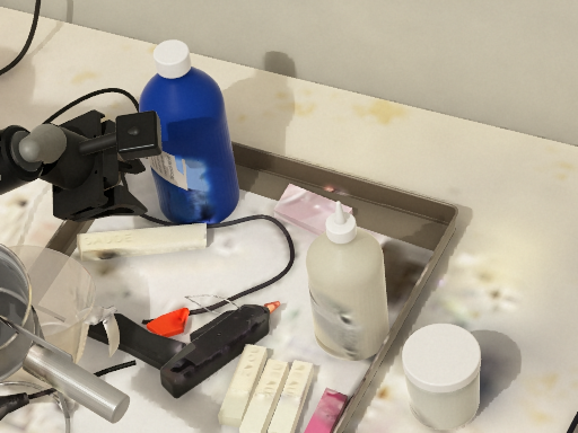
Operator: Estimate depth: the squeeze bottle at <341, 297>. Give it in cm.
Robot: around 192 cm
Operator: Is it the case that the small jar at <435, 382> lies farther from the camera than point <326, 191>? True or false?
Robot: false
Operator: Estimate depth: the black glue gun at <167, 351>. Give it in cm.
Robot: around 201 cm
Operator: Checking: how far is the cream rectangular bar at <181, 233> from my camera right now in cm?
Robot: around 212 cm
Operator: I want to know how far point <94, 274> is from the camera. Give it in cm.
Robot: around 212 cm
